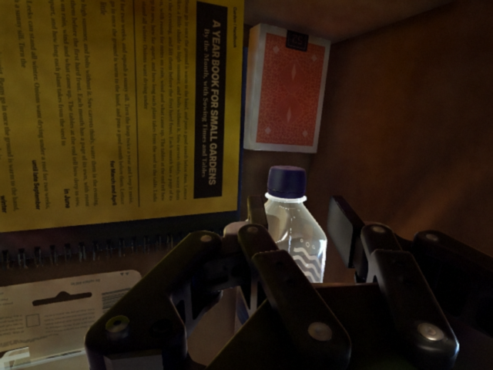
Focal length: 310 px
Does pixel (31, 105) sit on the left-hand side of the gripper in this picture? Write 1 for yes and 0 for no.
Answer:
1
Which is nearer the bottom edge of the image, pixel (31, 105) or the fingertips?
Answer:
The fingertips
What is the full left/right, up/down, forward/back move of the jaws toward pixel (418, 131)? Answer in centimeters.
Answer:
8.0 centimeters right / 3.6 centimeters up / 3.3 centimeters forward
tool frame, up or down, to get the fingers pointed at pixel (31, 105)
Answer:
Up
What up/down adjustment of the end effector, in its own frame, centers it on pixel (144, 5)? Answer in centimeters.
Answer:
10.5 centimeters up
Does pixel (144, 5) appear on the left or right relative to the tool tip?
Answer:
Left
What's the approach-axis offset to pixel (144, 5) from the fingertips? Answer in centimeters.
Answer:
Around 4.2 centimeters
